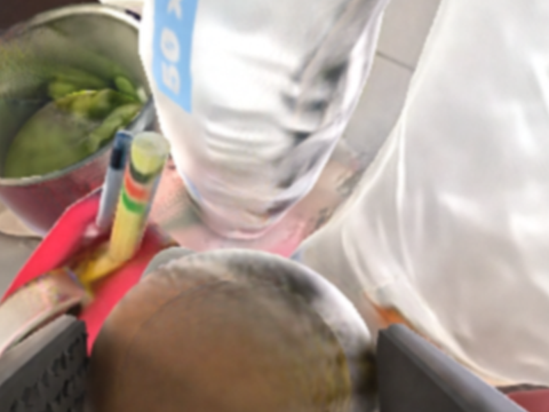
How far should I advance the hand so its fingertips are level with the surface at (537,205)? Reply in plain English.

Ignoring sideways offset, the surface at (537,205) is ahead of the fingertips along the gripper's axis by 23 mm.

Is the surface at (347,47) within 40 mm of the gripper's line of approach?

No

Estimate depth: the surface at (347,47). Reply in plain English.

Along the camera's viewing axis, the surface at (347,47) is 130 mm out.

Give the lateral move that would center the gripper on the surface at (537,205). Reply in plain English.

The off-center distance of the surface at (537,205) from the gripper centerline is 95 mm right.

up or down in the cam view to aim at the surface at (537,205)
Reply in plain English.

The gripper, to aim squarely at the surface at (537,205), must move in the image up.

